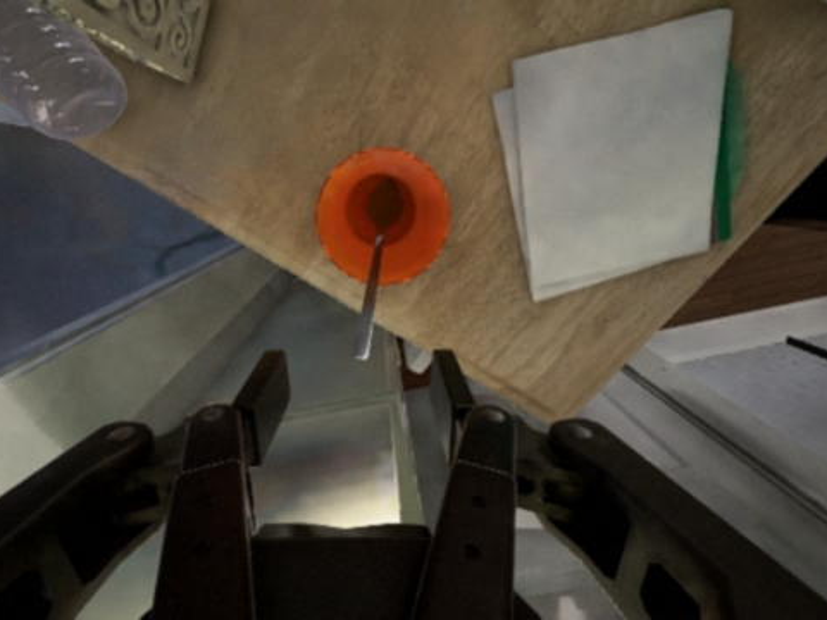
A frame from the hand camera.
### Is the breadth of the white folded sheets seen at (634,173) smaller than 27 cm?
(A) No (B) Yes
B

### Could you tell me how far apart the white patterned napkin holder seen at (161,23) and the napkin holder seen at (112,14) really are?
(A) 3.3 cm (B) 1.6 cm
A

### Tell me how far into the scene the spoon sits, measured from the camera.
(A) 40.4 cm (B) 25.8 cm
B

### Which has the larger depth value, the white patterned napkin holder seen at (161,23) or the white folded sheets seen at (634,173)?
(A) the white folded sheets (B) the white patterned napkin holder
A

